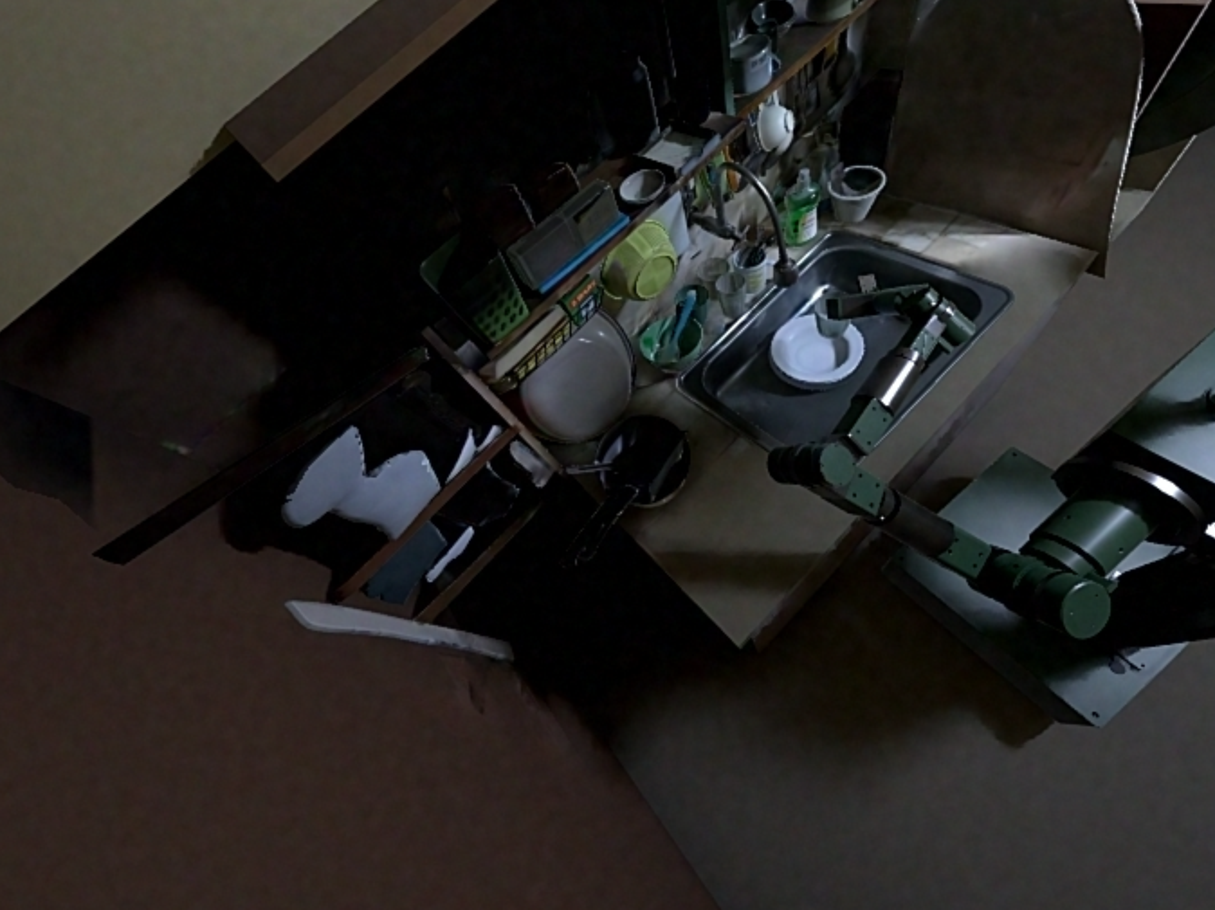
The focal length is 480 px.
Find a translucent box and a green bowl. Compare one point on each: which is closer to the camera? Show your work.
Translucent box: at (538, 260), depth ≈ 76.6 cm
Green bowl: at (687, 348), depth ≈ 123.6 cm
Depths: 76.6 < 123.6
Closer: translucent box
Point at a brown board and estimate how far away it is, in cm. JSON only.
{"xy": [1053, 103], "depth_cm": 90.4}
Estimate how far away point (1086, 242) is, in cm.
102.5
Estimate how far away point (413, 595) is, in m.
1.34
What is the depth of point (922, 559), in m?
1.41
